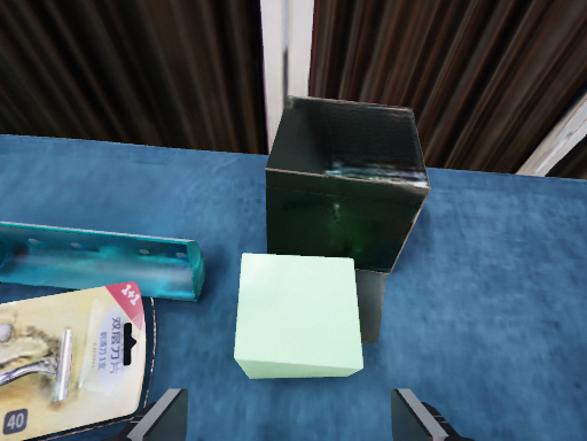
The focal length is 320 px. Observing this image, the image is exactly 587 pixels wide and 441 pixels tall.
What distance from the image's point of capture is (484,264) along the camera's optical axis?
27.8cm

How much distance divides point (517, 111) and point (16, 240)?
0.684m

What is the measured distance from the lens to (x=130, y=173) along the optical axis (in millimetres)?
327

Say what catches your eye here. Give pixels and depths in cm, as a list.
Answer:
- black box [336,148]: 22.6 cm
- green block [313,315]: 17.7 cm

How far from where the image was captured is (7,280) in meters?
0.255

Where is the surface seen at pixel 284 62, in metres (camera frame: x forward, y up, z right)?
(0.334, 0.165, -0.009)

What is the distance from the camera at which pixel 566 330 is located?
24.8cm

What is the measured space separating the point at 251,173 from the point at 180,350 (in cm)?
17.6

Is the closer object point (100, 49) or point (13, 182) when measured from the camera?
point (13, 182)

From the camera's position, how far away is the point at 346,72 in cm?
39.5

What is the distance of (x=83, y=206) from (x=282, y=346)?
24.9cm

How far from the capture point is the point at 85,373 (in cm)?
21.5

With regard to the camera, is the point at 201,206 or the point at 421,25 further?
the point at 421,25

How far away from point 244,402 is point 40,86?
0.425 metres

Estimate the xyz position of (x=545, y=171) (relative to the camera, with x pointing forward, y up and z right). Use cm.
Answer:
(59.7, 9.1, 47.0)

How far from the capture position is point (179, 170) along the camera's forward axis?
329 mm

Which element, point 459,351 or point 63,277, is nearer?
point 459,351

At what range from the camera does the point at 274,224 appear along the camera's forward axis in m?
0.245
